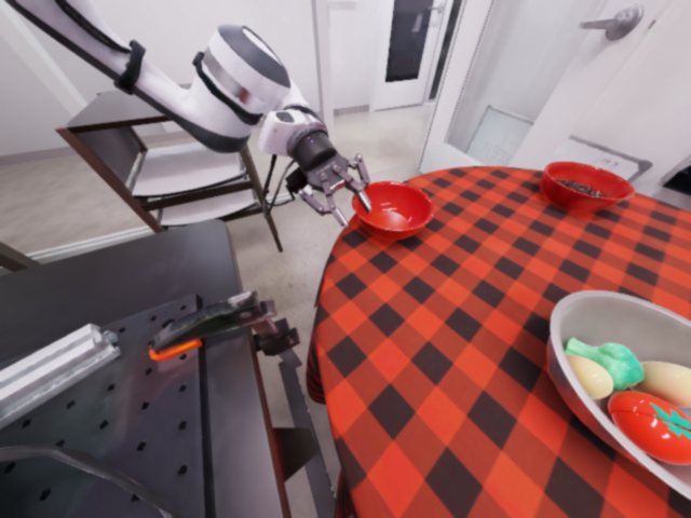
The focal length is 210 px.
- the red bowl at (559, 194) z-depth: 0.461 m.
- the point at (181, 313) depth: 0.204 m.
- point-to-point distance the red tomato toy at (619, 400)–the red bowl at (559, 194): 0.416 m.
